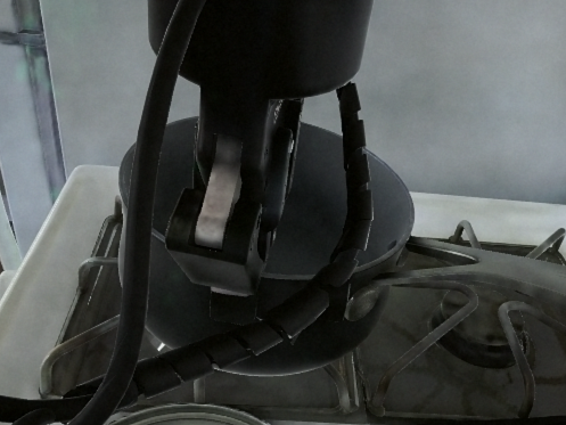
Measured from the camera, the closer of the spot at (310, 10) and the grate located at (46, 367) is the spot at (310, 10).
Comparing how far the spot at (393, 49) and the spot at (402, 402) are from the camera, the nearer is the spot at (402, 402).
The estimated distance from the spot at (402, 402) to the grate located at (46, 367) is 25 centimeters.
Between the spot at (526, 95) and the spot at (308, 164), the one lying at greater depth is the spot at (526, 95).
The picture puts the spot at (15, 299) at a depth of 45 centimeters.
